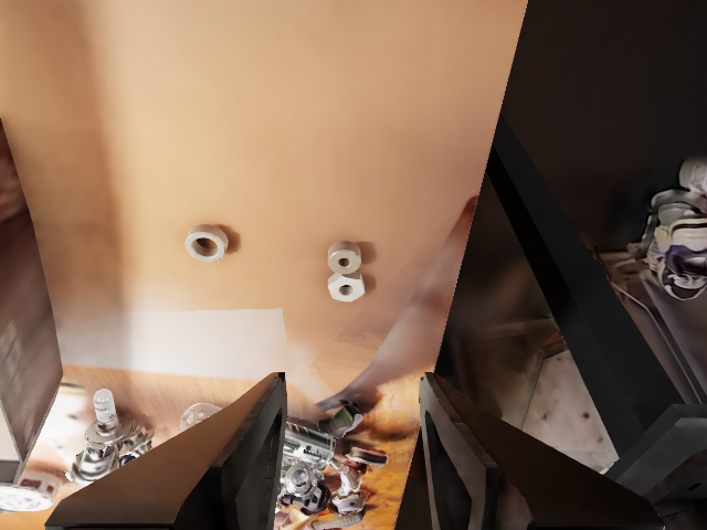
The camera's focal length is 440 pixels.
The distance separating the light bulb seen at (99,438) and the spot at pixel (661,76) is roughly 115.9 centimeters.
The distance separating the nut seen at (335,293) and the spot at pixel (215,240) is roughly 6.9 centimeters.
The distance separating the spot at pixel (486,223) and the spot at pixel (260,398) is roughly 114.0 centimeters.
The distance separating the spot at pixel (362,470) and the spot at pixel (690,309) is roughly 110.5 centimeters.
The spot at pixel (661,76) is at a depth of 92.8 centimeters.
